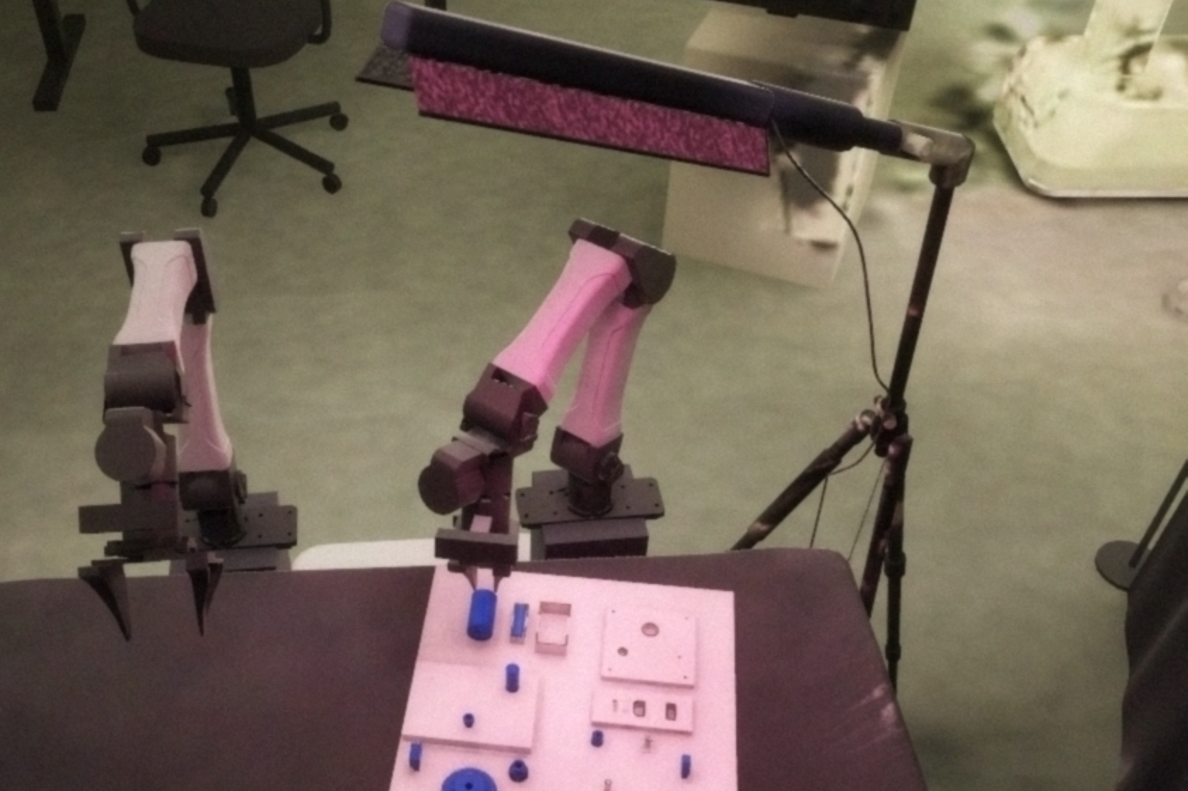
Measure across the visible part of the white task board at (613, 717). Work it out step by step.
Physical span ≈ 38.2 cm
Edges: (409, 693), (735, 732)
Span in the image = sqrt((735 - 409)^2 + (732 - 693)^2) = 328 px
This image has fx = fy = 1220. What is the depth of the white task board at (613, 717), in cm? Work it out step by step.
Distance = focal length * physical span / span in the image = 1220 * 38.2 / 328 = 142.1 cm
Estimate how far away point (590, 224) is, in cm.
139.0
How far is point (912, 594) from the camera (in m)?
2.514
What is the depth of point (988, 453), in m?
2.799
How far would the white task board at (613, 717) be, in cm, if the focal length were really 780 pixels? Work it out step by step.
Distance = focal length * physical span / span in the image = 780 * 38.2 / 328 = 90.8 cm
